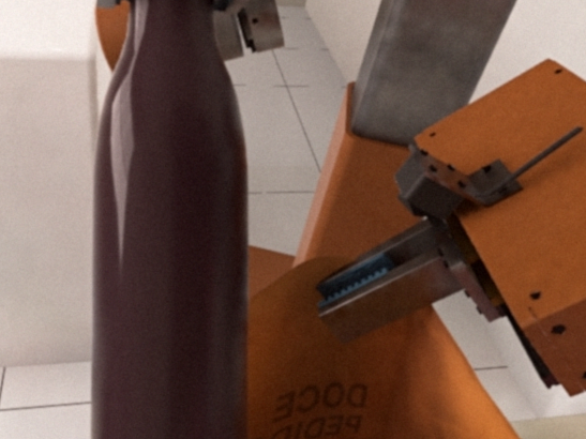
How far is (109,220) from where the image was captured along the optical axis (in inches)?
6.36

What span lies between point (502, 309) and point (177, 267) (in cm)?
16.5

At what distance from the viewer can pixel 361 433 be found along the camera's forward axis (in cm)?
40.0

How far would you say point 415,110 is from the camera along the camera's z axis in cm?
69.1

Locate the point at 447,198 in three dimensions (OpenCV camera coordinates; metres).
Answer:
(0.069, -0.012, 0.271)

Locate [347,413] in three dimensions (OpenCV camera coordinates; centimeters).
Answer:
(3.1, 11.5, 38.5)

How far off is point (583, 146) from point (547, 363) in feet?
0.320

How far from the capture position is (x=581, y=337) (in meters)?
0.227

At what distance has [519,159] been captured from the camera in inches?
11.18

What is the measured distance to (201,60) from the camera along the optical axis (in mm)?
162

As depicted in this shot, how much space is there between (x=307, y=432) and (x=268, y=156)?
5.648 ft

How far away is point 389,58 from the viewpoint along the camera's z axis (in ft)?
2.111

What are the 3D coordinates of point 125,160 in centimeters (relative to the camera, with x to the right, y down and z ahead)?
(-4.8, -1.8, 15.7)

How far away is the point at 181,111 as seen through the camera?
0.513ft

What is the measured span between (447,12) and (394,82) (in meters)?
0.102

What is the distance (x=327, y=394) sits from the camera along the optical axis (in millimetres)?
373
